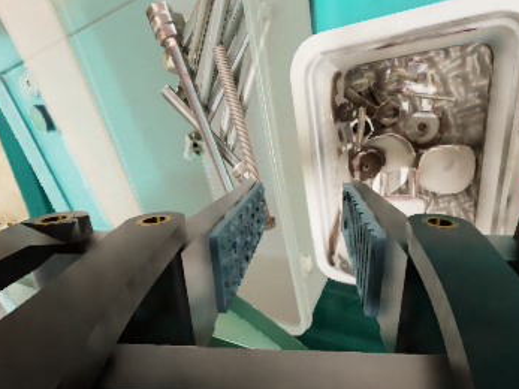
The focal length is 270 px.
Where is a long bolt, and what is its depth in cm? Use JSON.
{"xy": [166, 27], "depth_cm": 19.5}
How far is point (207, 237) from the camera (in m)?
0.060
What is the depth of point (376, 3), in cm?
16.2
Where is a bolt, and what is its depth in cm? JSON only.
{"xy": [205, 12], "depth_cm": 18.1}
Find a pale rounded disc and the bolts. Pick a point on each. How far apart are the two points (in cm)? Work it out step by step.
Pale rounded disc: pixel (447, 172), depth ≈ 16.2 cm
Bolts: pixel (207, 92), depth ≈ 20.9 cm
Difference in the image plane ≈ 17.6 cm
Depth difference = 20.9 − 16.2 = 4.7 cm
Distance = √(difference in the image plane² + depth difference²) = √(17.6² + 4.7²) = 18.2 cm
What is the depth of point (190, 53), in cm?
20.4
